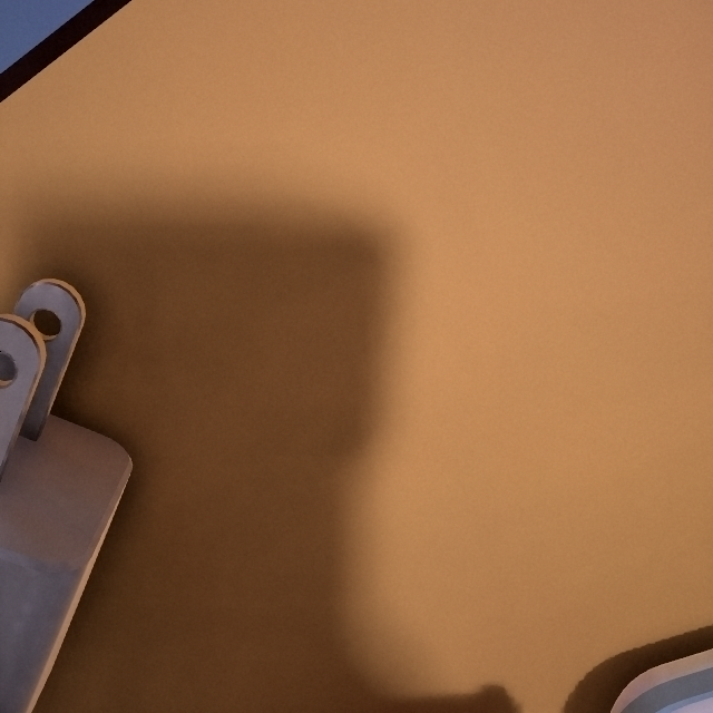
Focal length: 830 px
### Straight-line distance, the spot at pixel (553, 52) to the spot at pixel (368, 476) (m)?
Around 0.048 meters.

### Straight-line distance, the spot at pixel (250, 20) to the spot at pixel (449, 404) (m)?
Around 0.044 meters.

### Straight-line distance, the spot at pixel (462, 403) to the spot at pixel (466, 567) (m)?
Around 0.021 meters.

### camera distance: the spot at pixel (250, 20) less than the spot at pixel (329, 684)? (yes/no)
Yes.

